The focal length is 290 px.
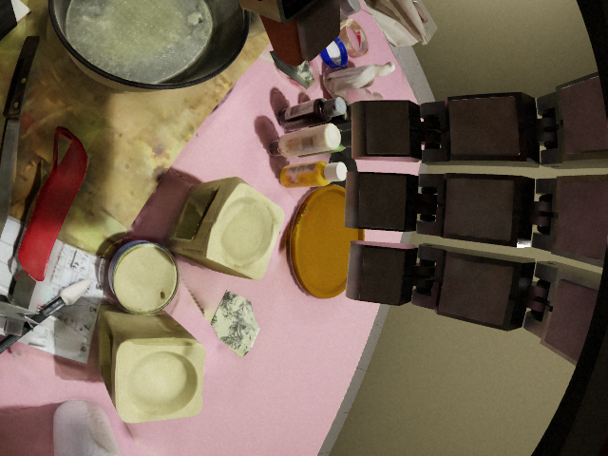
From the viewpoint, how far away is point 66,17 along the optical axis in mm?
174

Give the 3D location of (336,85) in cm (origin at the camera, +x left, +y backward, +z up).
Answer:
(-5.9, -47.7, 25.4)

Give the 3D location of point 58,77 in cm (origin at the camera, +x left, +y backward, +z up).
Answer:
(24.2, -18.7, 14.9)

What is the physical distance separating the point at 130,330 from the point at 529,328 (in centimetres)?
26.5

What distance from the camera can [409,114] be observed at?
0.414 ft

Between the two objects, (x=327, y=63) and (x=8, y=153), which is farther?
(x=327, y=63)

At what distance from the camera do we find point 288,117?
39.6cm

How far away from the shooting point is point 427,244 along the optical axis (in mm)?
145

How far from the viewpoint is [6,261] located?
0.539 feet

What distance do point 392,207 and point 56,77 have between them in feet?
1.056

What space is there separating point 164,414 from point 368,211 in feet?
0.746

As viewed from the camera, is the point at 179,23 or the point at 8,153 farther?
the point at 179,23

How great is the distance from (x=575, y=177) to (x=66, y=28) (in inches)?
16.01

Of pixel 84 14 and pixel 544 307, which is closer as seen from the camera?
pixel 544 307

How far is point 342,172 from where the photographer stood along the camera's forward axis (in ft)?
1.186

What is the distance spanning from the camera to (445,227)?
4.92 inches

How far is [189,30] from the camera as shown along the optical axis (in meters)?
0.286
